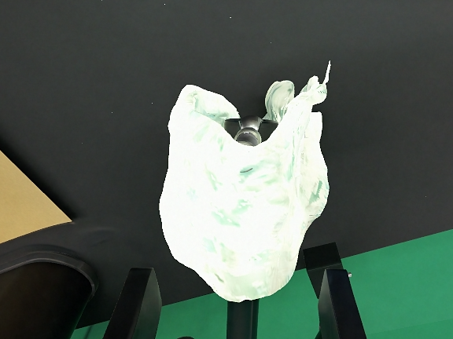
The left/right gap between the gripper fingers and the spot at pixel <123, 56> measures four inches to the left.
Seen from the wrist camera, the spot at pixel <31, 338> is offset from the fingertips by nine inches to the left.
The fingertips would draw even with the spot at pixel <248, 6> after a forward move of nine inches.
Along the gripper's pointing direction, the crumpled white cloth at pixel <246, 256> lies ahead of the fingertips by two inches.
